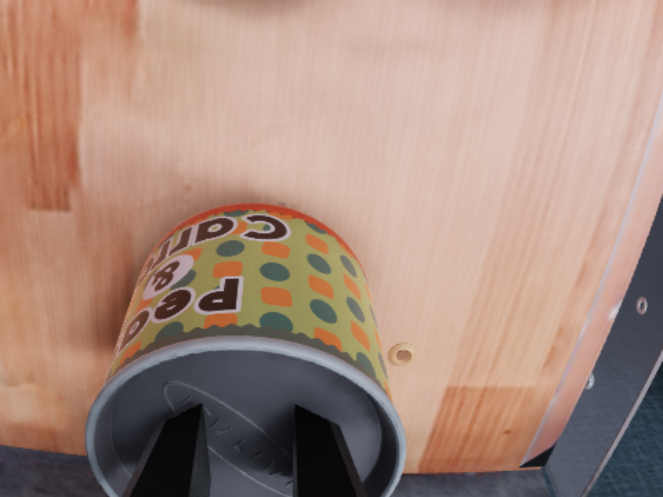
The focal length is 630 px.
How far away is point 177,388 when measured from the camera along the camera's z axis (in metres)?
0.122

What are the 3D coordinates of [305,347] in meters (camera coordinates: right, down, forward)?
(-0.005, 0.018, 0.113)

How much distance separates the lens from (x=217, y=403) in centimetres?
12.5

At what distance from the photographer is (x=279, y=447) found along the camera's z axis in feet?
0.434

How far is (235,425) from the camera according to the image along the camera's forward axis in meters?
0.128

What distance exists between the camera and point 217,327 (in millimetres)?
115

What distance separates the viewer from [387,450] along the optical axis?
0.133m

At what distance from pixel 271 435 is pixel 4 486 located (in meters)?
0.124

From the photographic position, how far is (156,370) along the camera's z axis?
12.0cm

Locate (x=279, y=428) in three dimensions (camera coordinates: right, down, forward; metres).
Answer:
(-0.011, 0.038, 0.130)

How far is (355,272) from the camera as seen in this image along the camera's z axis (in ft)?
0.519

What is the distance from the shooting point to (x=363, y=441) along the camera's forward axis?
0.133 metres

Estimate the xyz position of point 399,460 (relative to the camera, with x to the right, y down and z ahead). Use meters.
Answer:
(0.015, 0.045, 0.128)
